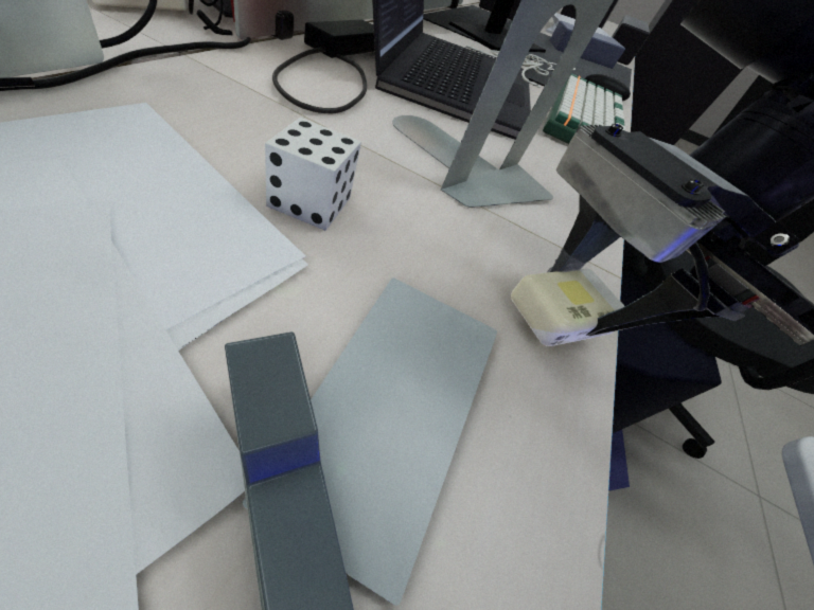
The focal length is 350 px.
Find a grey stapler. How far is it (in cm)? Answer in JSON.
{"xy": [280, 422], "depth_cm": 12.8}
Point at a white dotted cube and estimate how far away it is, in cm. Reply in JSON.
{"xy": [312, 195], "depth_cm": 27.3}
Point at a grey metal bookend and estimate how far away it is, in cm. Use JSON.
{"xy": [479, 179], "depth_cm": 40.9}
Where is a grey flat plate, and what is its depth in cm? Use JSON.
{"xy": [383, 444], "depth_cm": 18.8}
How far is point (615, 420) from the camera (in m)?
0.943
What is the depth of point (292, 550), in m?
0.121
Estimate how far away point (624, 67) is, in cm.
108.6
